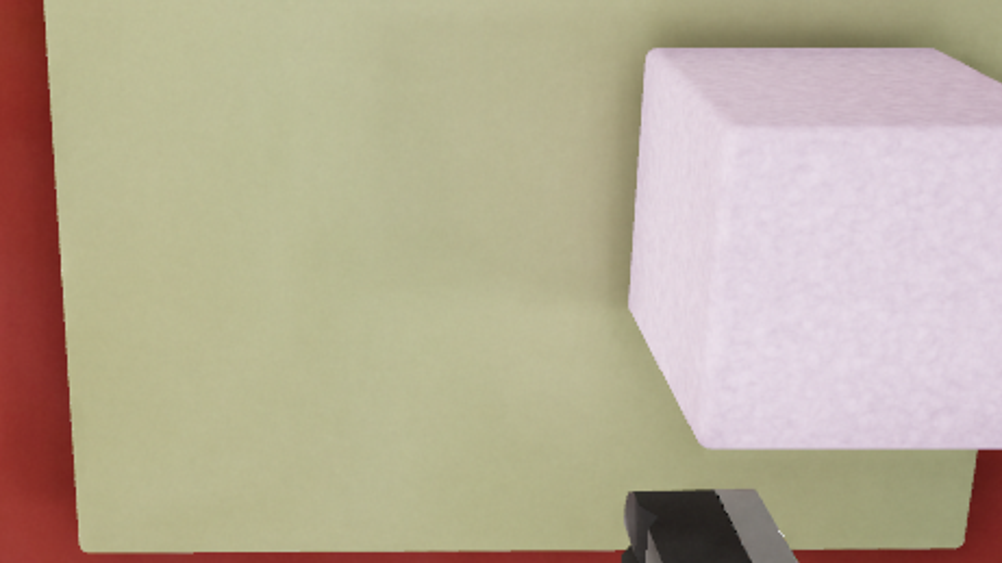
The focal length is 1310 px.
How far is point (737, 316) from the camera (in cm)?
21.8
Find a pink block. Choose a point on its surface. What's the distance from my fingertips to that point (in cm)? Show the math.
Where the fingertips would meet: pixel (297, 533), depth ~ 15.9 cm
Pink block: pixel (818, 283), depth ~ 21.7 cm
Forward = object depth - fingertip depth = 21.7 - 15.9 = 5.8 cm
Right of the fingertips ~ 8.4 cm
Down from the fingertips ~ -2.3 cm
Straight-line distance = sqrt(forward**2 + right**2 + down**2) = sqrt(5.8**2 + 8.4**2 + (-2.3)**2) = 10.5 cm
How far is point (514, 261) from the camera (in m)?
0.278
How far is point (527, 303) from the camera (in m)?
0.281
